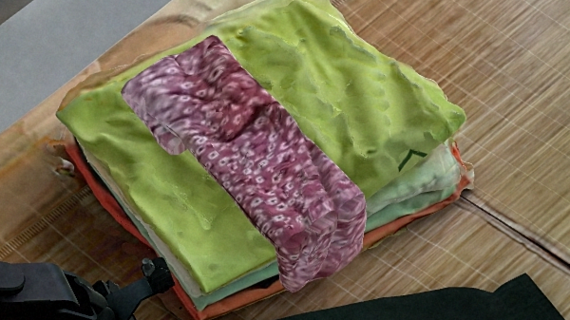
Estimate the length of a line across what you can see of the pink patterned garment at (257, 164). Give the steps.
Real span ~ 30.5 cm
Opposite edges: (163, 57), (346, 265)
Apparent span = sqrt((346 - 163)**2 + (265 - 57)**2) = 277 px
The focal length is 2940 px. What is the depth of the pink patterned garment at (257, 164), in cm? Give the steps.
Distance from the camera = focal length * real span / apparent span = 2940 * 30.5 / 277 = 323.7 cm
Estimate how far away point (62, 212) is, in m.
3.27
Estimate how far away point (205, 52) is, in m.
3.25
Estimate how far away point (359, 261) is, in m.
3.25
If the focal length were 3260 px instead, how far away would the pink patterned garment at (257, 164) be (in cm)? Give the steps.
Distance from the camera = focal length * real span / apparent span = 3260 * 30.5 / 277 = 359.0 cm
